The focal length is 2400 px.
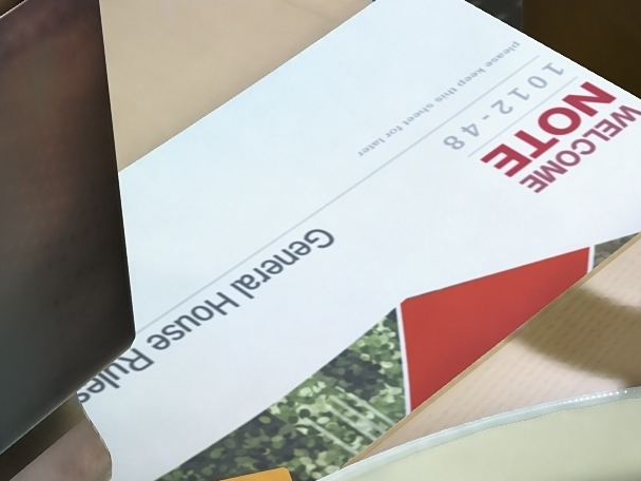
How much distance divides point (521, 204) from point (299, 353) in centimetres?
6.1

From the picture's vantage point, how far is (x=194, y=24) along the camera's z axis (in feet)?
1.75

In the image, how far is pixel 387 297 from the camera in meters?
0.46

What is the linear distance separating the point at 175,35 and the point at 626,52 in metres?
0.17

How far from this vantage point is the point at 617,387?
1.283 ft

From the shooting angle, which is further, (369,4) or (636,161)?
(369,4)

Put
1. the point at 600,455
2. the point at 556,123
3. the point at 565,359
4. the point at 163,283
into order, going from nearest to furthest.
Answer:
1. the point at 600,455
2. the point at 565,359
3. the point at 163,283
4. the point at 556,123

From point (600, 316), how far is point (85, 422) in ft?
0.40

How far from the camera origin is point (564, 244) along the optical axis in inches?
18.43

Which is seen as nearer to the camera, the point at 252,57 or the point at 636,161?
the point at 636,161

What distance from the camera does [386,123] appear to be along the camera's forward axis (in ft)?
1.63

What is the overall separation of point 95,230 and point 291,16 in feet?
0.83

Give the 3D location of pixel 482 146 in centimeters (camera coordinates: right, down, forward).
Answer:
(3.3, -1.9, 49.1)

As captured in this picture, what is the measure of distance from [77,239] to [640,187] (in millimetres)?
218

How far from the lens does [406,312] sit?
45.4cm

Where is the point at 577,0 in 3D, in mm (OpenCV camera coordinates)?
(70, -66, 657)

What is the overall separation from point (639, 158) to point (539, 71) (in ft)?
0.11

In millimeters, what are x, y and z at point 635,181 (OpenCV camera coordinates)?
(63, -12, 482)

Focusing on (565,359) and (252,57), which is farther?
(252,57)

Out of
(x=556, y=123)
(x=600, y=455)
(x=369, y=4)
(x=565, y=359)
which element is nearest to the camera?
(x=600, y=455)

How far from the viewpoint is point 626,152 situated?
0.49 meters

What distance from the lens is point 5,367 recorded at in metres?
0.28

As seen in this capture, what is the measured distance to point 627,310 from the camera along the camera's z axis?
0.41m
